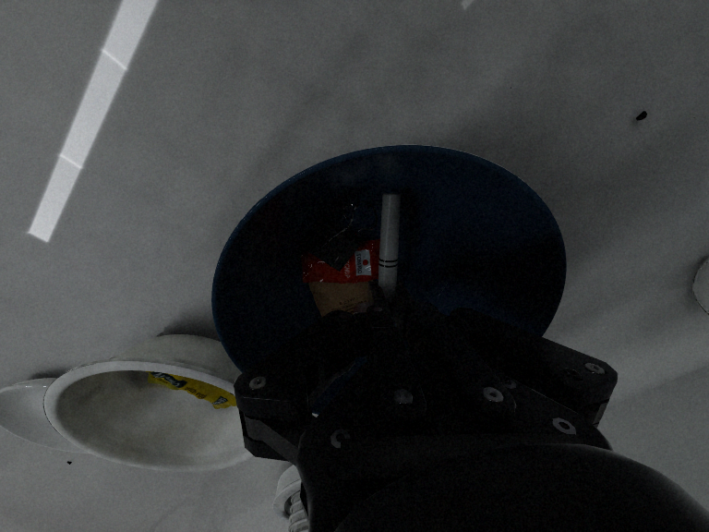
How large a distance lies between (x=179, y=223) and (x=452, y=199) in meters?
0.168

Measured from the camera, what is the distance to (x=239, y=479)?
364 millimetres

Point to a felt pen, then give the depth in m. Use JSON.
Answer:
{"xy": [390, 269], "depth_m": 0.151}

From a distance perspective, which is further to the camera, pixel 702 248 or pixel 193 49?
pixel 702 248

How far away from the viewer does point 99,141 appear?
0.135 m

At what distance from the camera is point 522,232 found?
12.1cm

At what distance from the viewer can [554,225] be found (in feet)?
0.343

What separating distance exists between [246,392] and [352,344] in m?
0.053

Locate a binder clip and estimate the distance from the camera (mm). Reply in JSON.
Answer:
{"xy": [316, 244], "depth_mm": 163}

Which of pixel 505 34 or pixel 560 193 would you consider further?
pixel 560 193

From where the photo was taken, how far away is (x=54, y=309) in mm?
190

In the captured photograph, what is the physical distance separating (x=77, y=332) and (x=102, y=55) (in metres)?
0.204

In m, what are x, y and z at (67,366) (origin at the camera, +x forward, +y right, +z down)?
(0.223, -0.255, 0.089)

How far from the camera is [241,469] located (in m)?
0.347

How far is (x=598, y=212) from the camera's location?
6.86 inches

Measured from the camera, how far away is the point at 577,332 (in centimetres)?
23.9

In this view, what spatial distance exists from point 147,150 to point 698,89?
0.307 meters

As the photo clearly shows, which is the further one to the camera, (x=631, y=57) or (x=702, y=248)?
(x=702, y=248)

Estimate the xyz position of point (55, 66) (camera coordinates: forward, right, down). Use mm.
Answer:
(118, -141, -94)
